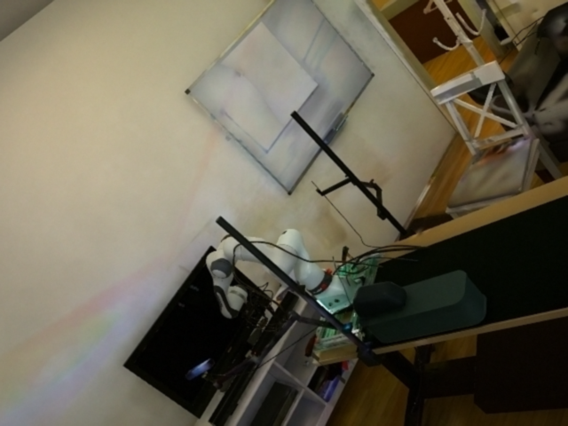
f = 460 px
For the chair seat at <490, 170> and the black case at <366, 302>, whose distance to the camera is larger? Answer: the chair seat
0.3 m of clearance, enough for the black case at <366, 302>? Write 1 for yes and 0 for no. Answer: 1
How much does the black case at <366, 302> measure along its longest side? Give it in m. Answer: about 0.19 m
